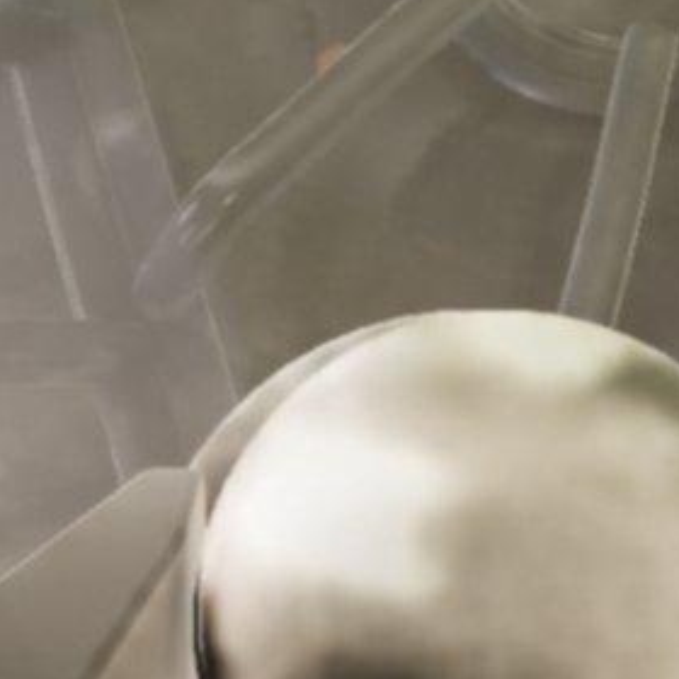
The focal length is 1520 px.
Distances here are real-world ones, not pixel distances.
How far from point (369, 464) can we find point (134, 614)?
0.059ft

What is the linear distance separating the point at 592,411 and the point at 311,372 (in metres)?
0.03

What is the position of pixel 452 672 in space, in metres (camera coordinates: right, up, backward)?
(0.007, -0.020, -0.089)

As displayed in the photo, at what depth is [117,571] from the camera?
8.8 cm

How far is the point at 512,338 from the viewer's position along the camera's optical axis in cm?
9.5

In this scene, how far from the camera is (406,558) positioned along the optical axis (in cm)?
9.1

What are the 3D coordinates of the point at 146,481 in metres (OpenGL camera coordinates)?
(-0.013, -0.010, -0.104)

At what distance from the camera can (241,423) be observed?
0.12 m

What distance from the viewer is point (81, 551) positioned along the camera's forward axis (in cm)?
9.1

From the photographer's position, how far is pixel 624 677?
0.293 ft

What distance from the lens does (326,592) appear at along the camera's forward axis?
91 millimetres

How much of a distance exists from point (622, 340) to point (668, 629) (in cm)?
1.8

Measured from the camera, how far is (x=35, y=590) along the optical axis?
0.278 feet

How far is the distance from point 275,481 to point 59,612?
17mm

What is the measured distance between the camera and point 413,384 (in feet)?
0.31

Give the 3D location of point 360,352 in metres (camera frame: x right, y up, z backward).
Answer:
(0.001, -0.001, -0.095)
